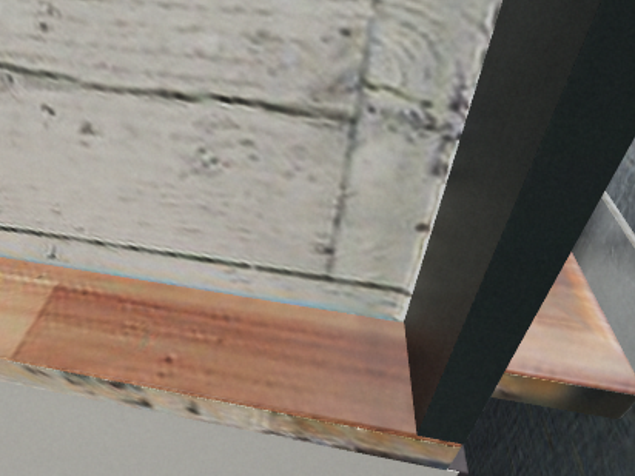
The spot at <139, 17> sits 0.093 metres from the camera.
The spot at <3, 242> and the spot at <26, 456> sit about 0.078 metres from each other.
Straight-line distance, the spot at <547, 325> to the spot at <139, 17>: 0.142 metres.
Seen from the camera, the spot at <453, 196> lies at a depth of 0.113 metres.
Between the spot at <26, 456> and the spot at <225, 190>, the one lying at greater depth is the spot at <26, 456>.
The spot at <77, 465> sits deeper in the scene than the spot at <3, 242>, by 0.021 metres.
